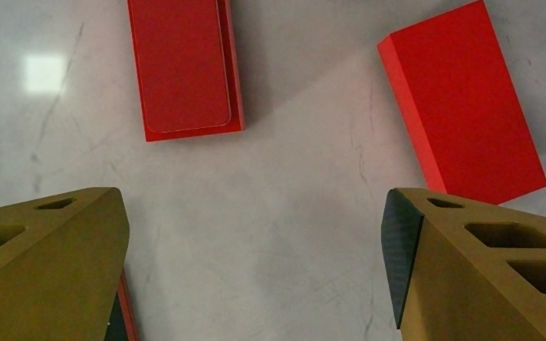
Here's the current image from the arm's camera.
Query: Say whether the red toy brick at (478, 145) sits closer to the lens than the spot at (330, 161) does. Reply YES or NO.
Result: YES.
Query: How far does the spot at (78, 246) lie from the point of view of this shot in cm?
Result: 7.2 cm.
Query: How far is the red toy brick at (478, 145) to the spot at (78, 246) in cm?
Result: Just about 11.9 cm.
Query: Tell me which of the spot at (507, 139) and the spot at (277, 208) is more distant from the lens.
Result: It would be the spot at (277, 208).
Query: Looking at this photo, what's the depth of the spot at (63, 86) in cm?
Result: About 16.1 cm from the camera.
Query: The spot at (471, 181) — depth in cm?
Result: Looks like 13.8 cm.
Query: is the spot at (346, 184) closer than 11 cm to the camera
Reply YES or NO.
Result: NO.
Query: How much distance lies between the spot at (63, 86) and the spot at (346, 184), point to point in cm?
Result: Roughly 11.2 cm.
